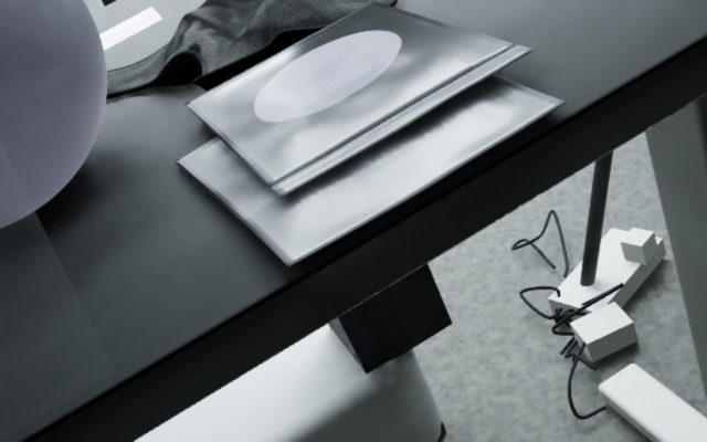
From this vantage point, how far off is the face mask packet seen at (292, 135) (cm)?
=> 39.5 cm
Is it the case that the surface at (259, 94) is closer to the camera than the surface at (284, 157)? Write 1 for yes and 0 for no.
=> 0
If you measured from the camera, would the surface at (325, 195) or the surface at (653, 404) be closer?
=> the surface at (325, 195)
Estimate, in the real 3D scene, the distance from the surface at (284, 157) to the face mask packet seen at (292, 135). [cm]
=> 1.7 cm
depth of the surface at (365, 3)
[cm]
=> 53.4 cm
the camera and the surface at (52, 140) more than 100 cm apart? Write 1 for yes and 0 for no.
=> 0
